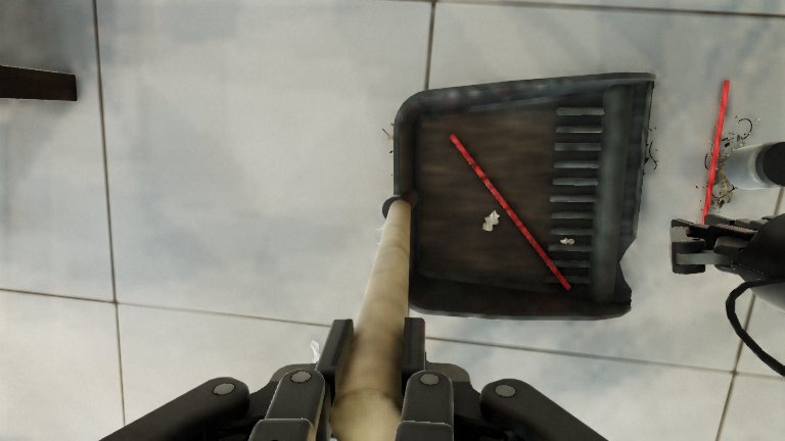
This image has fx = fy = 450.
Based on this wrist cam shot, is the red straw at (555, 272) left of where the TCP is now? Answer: No.
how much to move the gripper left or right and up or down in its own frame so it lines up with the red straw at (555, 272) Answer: Right 0.168 metres, down 0.084 metres.
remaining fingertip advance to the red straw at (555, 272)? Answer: 0.334 metres.
